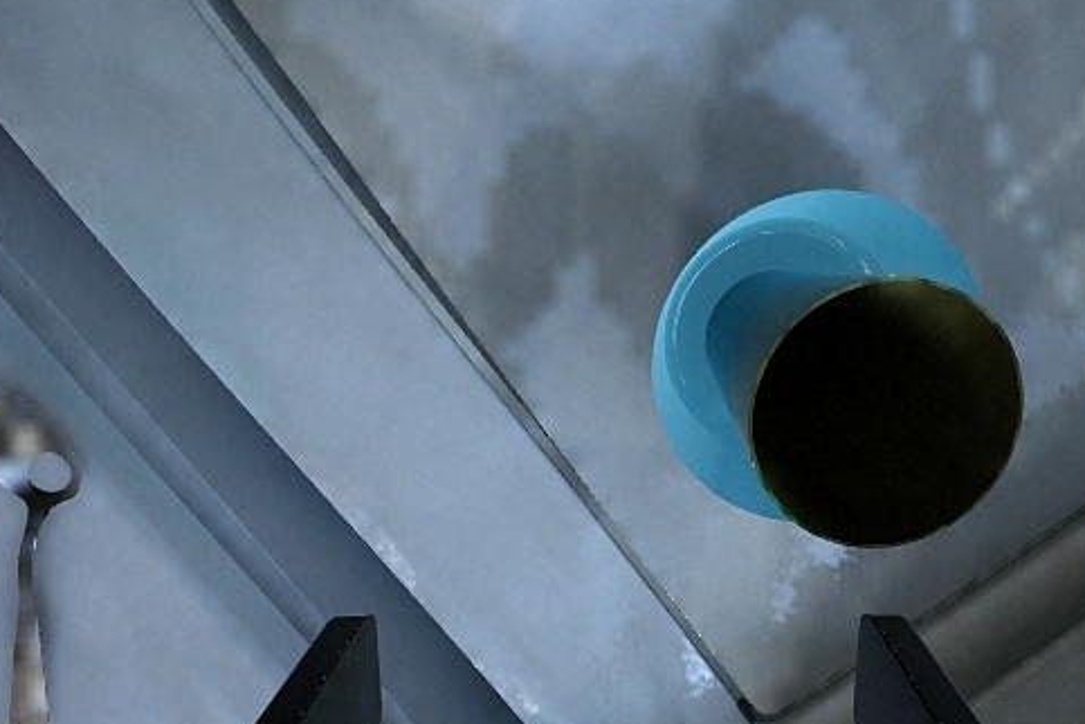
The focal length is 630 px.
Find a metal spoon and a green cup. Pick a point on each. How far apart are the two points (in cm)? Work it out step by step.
Metal spoon: pixel (3, 448), depth: about 24.6 cm
Green cup: pixel (886, 426), depth: about 22.1 cm
Gap in the image plane: about 33.2 cm
Depth gap = 24.6 - 22.1 = 2.5 cm
Distance = sqrt(gap in the image plane^2 + depth gap^2) = sqrt(33.2^2 + 2.5^2) = 33.3 cm
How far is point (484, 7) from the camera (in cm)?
24.1
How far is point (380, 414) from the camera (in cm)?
26.6
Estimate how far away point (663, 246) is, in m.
0.259
